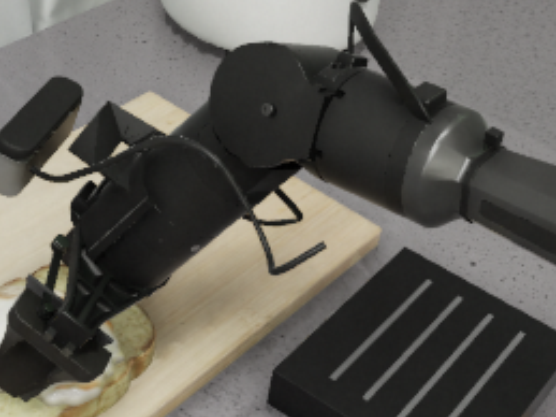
**Give me the depth of the surface at (492, 248). Report lengths in inches.**
Seen from the camera, the surface at (492, 248) lies at a depth of 33.8 inches.

**Who's farther from the camera here, the surface at (252, 293) or the surface at (76, 241)?**
Ranking the surface at (252, 293) and the surface at (76, 241) by depth, the farther comes out as the surface at (252, 293).

**How far is the surface at (250, 114) from me, looking through this camera (inches)?**
The camera is separated from the surface at (250, 114) by 20.9 inches.

**How far from the surface at (166, 74) is the surface at (387, 76) (inches)?**
Straight-line distance, the surface at (387, 76) to the surface at (166, 74): 20.0 inches.

**Say which is nearer to the lens: the surface at (153, 9) or the surface at (387, 76).**
Comparing how far the surface at (153, 9) and the surface at (387, 76) are from the camera, the nearer is the surface at (387, 76).

**Depth of the surface at (166, 74) from the viewer (inches)?**
The camera depth at the surface at (166, 74) is 38.8 inches.

**how far apart the surface at (153, 9) and the surface at (492, 248)
Report lengths in inches.**
The surface at (153, 9) and the surface at (492, 248) sit about 16.0 inches from each other.

**In three-dimensional space, how far apart are the surface at (252, 293) and the surface at (76, 241) (inches)?**
Going straight from the surface at (252, 293) to the surface at (76, 241) covers 7.3 inches.

